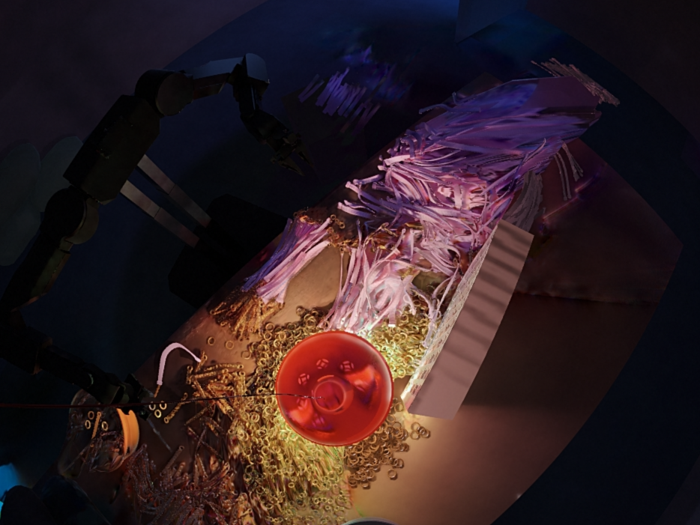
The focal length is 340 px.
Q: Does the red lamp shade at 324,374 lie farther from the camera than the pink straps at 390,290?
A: No
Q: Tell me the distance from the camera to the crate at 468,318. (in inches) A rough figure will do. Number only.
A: 21
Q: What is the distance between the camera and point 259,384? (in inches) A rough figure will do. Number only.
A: 38
